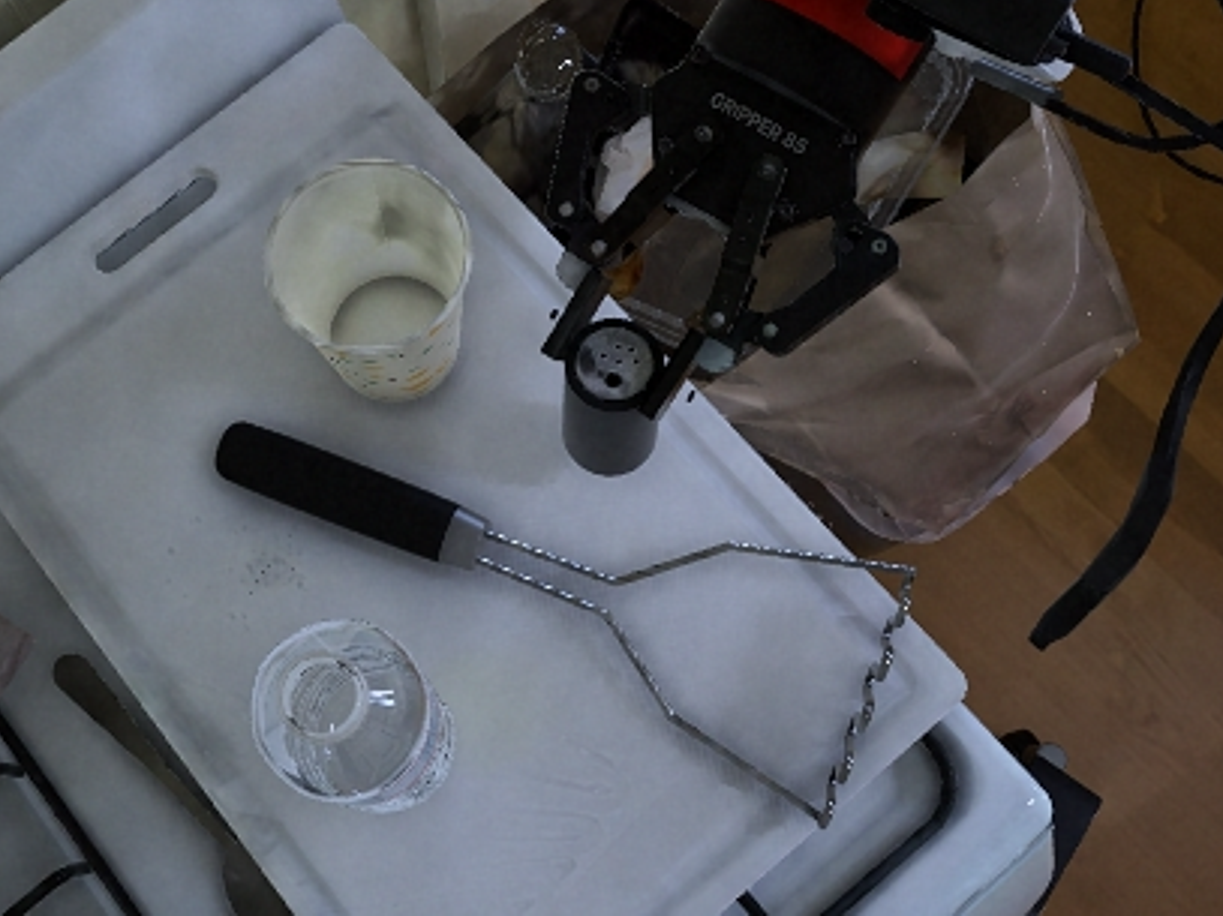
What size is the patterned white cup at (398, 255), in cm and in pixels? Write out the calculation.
Real size ≈ 8.4 cm
Edges: (312, 342), (456, 198)
Size in the image = √((456 − 312)² + (342 − 198)²) = 204 px
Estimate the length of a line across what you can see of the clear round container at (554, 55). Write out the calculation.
Real size ≈ 5.0 cm
Edges: (549, 21), (549, 102)
Size in the image = 102 − 21 = 81 px
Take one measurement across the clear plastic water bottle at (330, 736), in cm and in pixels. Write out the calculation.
Real size ≈ 5.9 cm
Edges: (279, 774), (420, 672)
Size in the image = √((420 − 279)² + (774 − 672)²) = 174 px
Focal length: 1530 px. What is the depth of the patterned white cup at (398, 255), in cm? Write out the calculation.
Distance from the camera = focal length × real size / size in the image = 1530 × 8.4 / 204 = 63.0 cm
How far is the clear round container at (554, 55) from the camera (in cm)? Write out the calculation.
Distance from the camera = focal length × real size / size in the image = 1530 × 5.0 / 81 = 94.4 cm
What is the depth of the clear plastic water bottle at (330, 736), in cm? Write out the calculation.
Distance from the camera = focal length × real size / size in the image = 1530 × 5.9 / 174 = 51.9 cm
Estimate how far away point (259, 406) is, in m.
0.729
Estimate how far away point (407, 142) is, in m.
0.766
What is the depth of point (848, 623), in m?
0.673
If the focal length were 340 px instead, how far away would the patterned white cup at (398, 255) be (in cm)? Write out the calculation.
Distance from the camera = focal length × real size / size in the image = 340 × 8.4 / 204 = 14.0 cm
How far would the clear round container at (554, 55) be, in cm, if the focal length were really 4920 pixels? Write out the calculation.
Distance from the camera = focal length × real size / size in the image = 4920 × 5.0 / 81 = 303.7 cm
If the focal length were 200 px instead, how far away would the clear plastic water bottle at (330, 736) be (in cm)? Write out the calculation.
Distance from the camera = focal length × real size / size in the image = 200 × 5.9 / 174 = 6.8 cm
